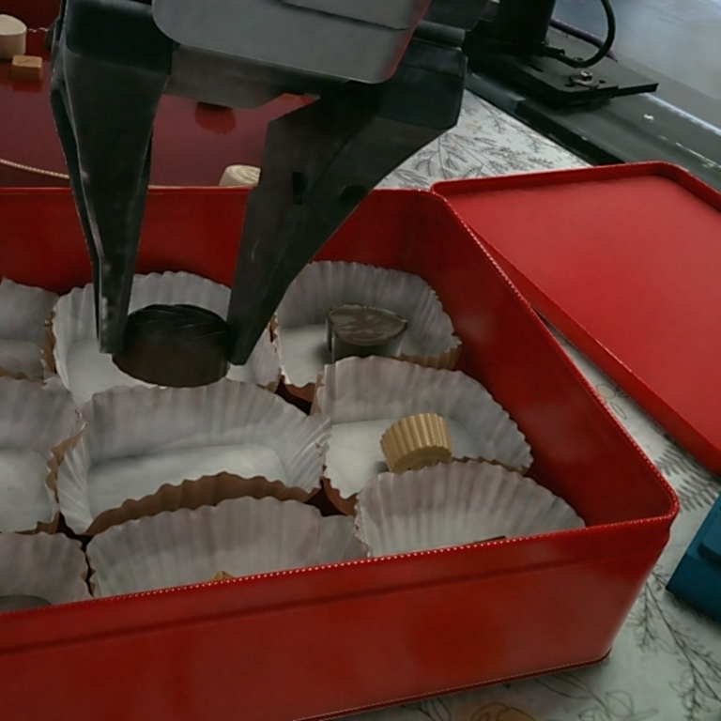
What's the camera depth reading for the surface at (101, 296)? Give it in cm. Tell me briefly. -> The surface at (101, 296) sits about 25.5 cm away.
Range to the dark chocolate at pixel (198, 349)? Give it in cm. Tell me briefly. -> Around 27.7 cm.
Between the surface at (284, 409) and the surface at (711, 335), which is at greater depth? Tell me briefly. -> Looks like the surface at (711, 335).
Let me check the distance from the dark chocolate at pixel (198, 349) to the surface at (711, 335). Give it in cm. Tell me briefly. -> I get 29.8 cm.
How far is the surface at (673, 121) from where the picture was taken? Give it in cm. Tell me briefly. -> Roughly 71.4 cm.
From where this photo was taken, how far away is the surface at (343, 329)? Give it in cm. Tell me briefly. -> Depth: 38.4 cm.
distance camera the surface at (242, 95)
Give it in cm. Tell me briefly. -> The camera is 26.5 cm from the surface at (242, 95).
